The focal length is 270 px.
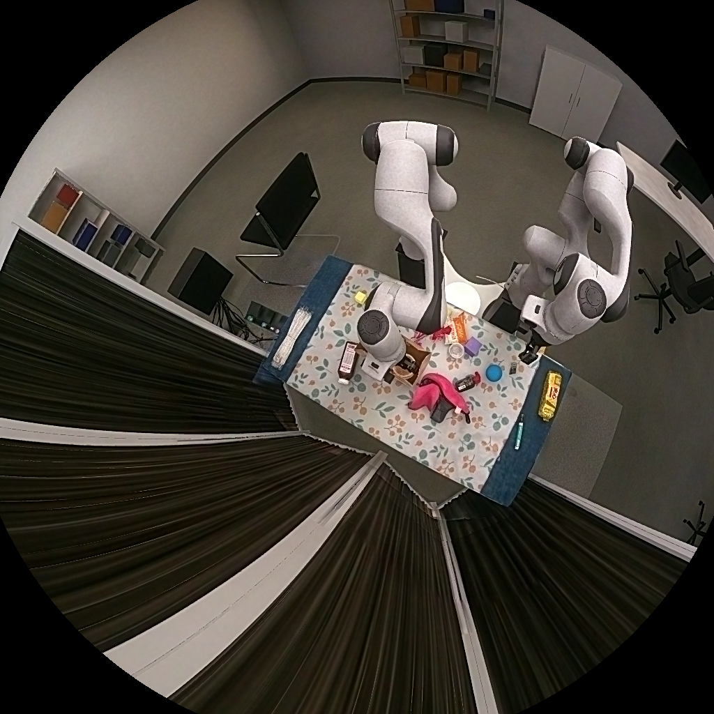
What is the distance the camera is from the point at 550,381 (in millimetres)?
838

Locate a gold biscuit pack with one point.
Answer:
(549,402)

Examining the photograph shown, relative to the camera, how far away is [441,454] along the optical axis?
2.980 ft

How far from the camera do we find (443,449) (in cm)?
91.0

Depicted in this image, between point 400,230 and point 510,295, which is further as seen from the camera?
point 510,295

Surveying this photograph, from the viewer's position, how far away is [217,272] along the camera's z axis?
1.981 m

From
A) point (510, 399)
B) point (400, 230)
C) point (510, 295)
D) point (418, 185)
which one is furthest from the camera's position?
point (510, 295)

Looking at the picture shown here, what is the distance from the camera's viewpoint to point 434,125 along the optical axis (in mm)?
409

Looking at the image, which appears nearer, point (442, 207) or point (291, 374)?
point (442, 207)

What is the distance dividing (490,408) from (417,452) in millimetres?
321

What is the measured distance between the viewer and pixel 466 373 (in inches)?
37.61

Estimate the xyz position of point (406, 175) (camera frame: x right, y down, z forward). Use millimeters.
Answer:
(92, -335, 413)

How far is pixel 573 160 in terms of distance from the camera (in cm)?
39.6

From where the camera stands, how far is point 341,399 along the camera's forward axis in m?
1.025

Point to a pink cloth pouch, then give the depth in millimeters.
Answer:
(430, 392), 872 millimeters

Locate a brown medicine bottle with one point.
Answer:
(343, 369)

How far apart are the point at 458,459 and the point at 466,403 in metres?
0.210

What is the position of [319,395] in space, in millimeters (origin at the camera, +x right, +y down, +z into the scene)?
(-146, 152, 1042)

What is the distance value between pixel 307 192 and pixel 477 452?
161.8cm

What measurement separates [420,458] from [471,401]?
28.3 cm
